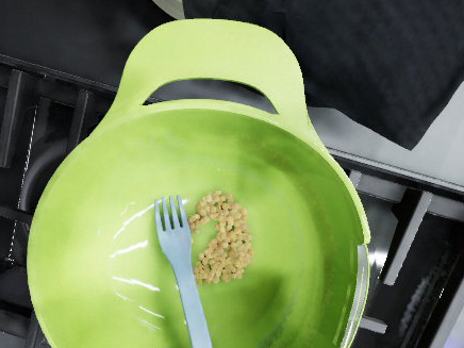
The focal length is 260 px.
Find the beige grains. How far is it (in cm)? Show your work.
Pixel: (209, 211)
Opposite edges: (191, 215), (222, 215)
Size in pixels = 222 - 191 = 31 px
Physical size ≈ 2.5 cm
Depth = focal length · physical size / size in pixels = 260 · 2.5 / 31 = 21.0 cm
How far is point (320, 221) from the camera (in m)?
0.171
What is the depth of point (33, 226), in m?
0.140
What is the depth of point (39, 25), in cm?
21.6
